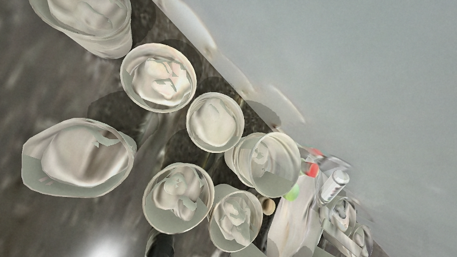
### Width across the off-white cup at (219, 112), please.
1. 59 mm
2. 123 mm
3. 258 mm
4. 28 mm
1. 59 mm

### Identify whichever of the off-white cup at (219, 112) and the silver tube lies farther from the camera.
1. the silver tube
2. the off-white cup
1. the silver tube

